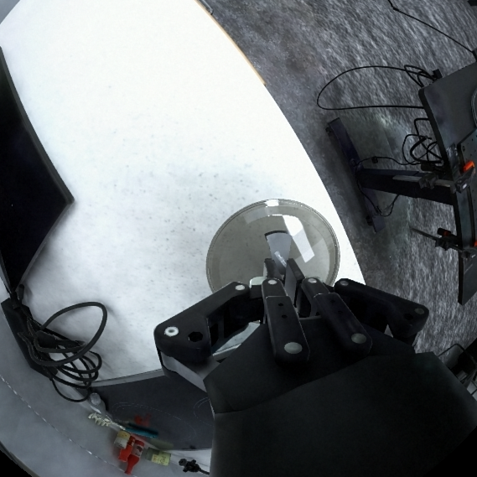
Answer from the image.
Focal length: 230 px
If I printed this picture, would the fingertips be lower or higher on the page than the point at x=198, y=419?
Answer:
higher
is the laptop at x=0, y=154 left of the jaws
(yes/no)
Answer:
yes
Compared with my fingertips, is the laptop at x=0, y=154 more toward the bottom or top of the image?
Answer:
top
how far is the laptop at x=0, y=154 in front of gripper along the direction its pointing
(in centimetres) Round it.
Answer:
3 cm
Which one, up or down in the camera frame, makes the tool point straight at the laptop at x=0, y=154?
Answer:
up
